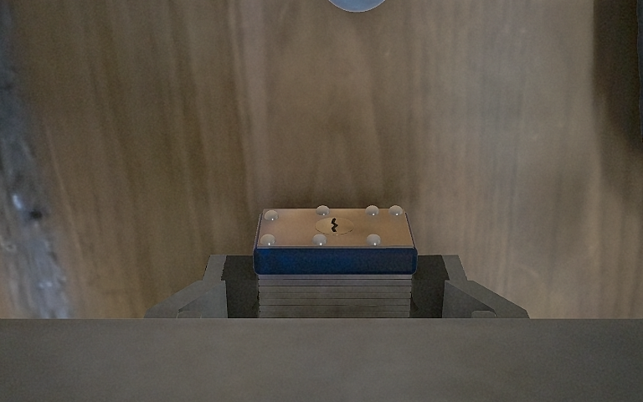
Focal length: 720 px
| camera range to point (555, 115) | 8.6 in |
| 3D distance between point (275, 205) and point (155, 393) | 4.0 in |
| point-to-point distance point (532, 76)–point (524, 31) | 0.6 in |
